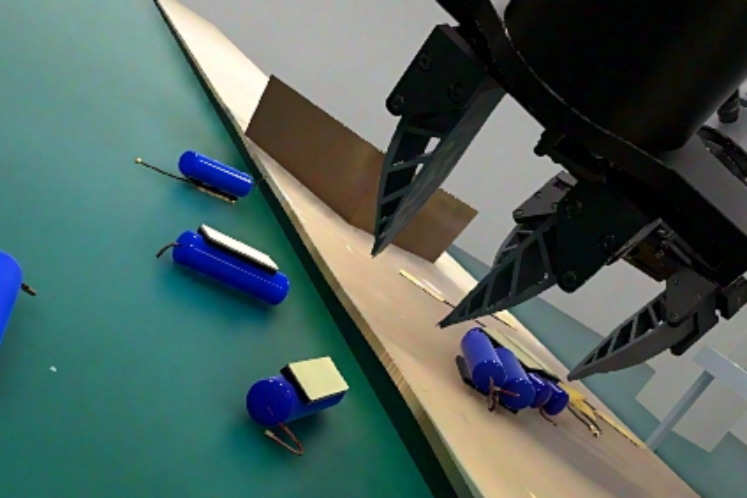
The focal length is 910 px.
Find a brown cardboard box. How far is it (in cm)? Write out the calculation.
Position in the image: (333, 157)
Edges: (301, 184), (343, 124)
Apparent size = sqrt((343 - 301)^2 + (184 - 124)^2) = 73 px
True size: about 6.8 cm
Distance = focal length * true size / apparent size = 910 * 6.8 / 73 = 84.8 cm
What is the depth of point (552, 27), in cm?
24.1
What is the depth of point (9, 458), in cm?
22.2
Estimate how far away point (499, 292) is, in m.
0.31
